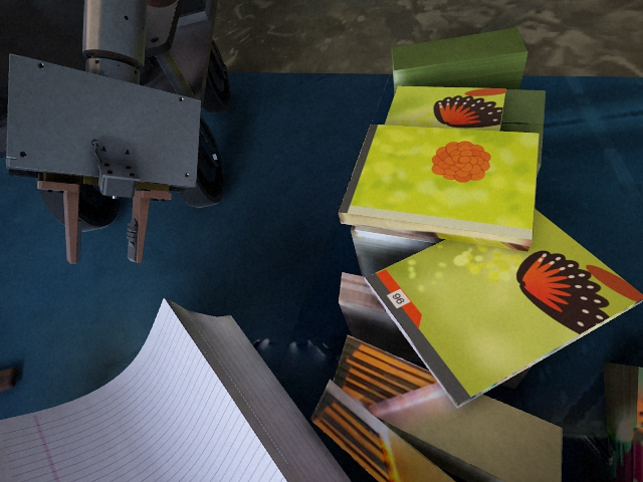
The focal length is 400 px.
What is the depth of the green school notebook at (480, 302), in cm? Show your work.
Physical size ≈ 22.7 cm
Edge pixels: (409, 343), (581, 245)
Size in pixels = √((581 − 409)² + (343 − 245)²) = 198 px
Distance = focal length × physical size ÷ size in pixels = 400 × 22.7 ÷ 198 = 45.9 cm
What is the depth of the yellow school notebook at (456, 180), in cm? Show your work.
Physical size ≈ 22.6 cm
Edge pixels: (355, 165), (535, 192)
Size in pixels = √((535 − 355)² + (192 − 165)²) = 182 px
Distance = focal length × physical size ÷ size in pixels = 400 × 22.6 ÷ 182 = 49.7 cm
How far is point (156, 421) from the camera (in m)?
0.413
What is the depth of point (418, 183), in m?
0.514
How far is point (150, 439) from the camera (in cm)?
40.4
